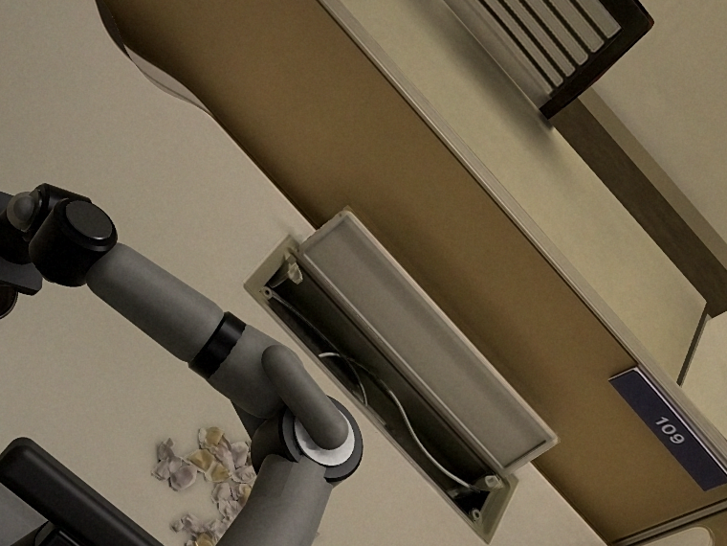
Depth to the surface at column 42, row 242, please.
Close to 112 cm.
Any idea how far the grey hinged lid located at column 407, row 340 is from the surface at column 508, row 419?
About 19 cm, straight-line.
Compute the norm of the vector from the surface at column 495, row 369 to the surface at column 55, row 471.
~99 cm
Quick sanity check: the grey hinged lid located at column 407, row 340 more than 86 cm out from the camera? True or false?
True
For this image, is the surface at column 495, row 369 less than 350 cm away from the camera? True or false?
True
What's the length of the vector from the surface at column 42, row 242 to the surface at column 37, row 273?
Looks like 16 cm.
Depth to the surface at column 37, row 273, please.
That's 127 cm.
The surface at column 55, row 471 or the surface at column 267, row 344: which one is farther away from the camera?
The surface at column 267, row 344 is deeper.
